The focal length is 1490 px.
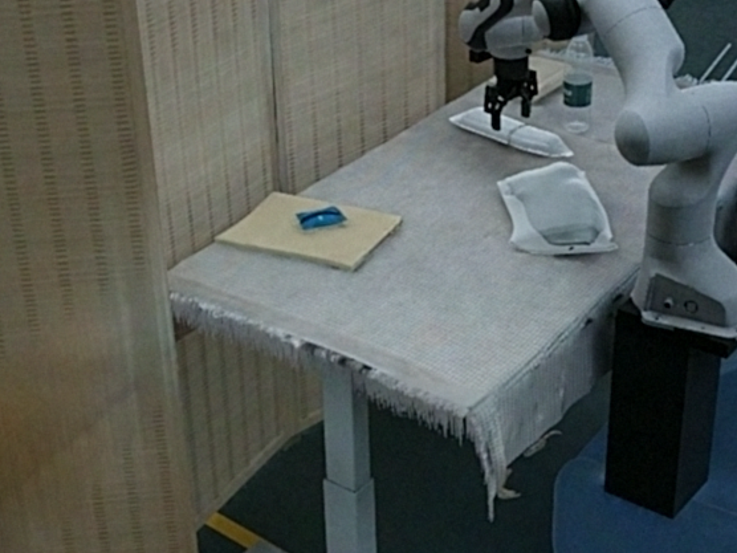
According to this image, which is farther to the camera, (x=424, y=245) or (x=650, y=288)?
(x=424, y=245)

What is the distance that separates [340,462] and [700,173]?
33.72 inches

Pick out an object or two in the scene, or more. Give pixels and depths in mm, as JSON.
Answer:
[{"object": "pale yellow rectangular slab", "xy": [277, 224], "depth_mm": 2897}, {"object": "clear water bottle", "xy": [582, 121], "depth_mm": 3241}, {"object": "translucent white pouch", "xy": [541, 203], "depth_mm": 2836}]

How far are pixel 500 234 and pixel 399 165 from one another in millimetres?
367

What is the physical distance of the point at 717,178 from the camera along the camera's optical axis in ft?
8.007

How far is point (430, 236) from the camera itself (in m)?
2.865

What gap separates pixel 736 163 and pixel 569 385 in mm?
749

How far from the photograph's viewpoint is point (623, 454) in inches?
107.15

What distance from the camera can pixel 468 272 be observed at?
8.993 ft

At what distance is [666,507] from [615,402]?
0.710 feet

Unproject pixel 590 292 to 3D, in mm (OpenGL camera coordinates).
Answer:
(395, -28, -2671)

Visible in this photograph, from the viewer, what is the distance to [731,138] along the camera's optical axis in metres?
2.415

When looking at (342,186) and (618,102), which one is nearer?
(342,186)

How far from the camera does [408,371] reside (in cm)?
246.1

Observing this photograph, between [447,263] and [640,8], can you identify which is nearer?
[640,8]

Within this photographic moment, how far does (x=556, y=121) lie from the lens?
3308 millimetres

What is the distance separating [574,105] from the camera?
10.573 feet

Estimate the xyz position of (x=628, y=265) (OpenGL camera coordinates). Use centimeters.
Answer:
(47.6, 1.9, -274.8)
